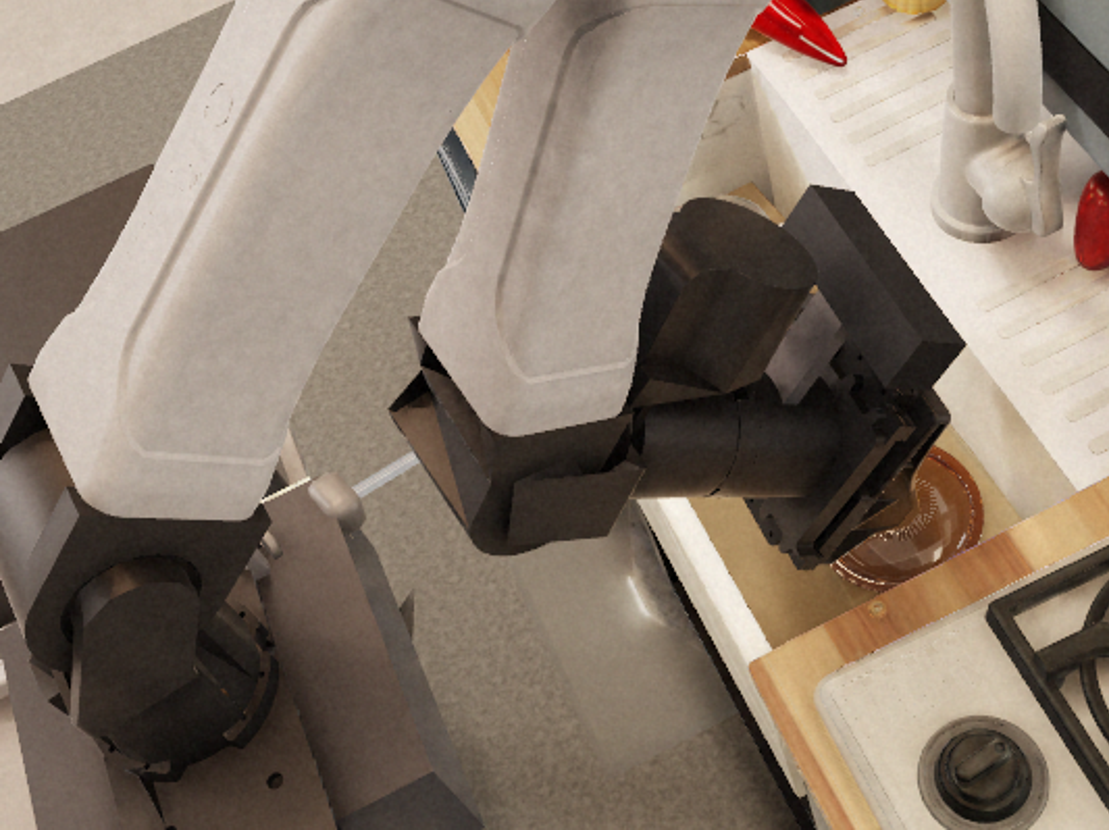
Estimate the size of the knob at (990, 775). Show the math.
Actual size ≈ 3.6 cm
Opposite edges: (934, 775), (1031, 775)
Size in the image = 1031 − 934 = 97 px
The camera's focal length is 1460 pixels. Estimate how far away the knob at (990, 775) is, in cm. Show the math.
Distance = focal length × actual size ÷ size in the image = 1460 × 3.6 ÷ 97 = 54.2 cm
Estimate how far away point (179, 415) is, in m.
0.407
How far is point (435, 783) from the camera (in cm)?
52.4
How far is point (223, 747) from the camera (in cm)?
52.4
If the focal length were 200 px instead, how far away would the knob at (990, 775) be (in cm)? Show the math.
Distance = focal length × actual size ÷ size in the image = 200 × 3.6 ÷ 97 = 7.4 cm
